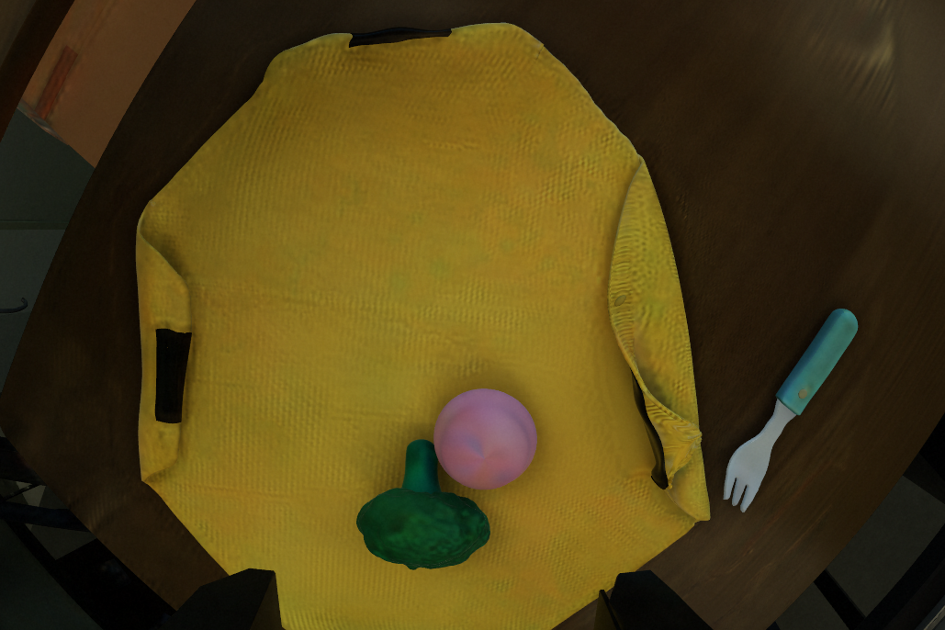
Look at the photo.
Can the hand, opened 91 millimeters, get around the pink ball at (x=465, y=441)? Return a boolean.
true

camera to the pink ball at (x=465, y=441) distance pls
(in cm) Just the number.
21.0

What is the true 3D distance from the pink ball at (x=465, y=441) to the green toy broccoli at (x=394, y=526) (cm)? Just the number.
4.4

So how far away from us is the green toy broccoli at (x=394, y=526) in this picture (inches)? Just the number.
8.1

